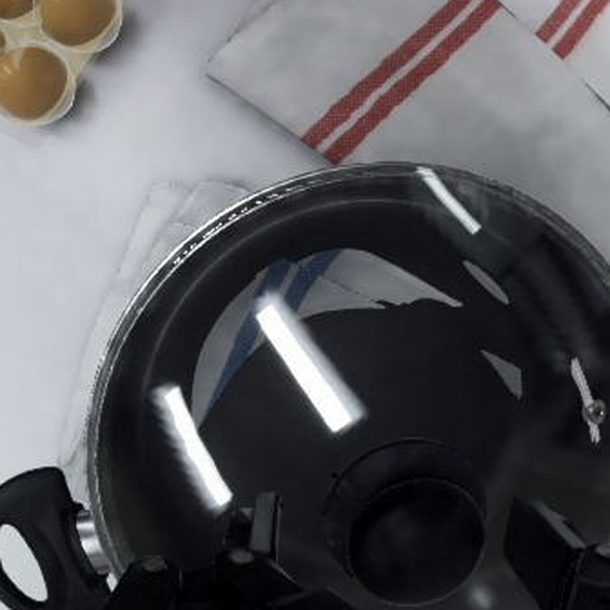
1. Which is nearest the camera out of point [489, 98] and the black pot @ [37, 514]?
The black pot @ [37, 514]
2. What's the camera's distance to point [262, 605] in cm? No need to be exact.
9 cm
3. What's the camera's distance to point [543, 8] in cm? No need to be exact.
28 cm
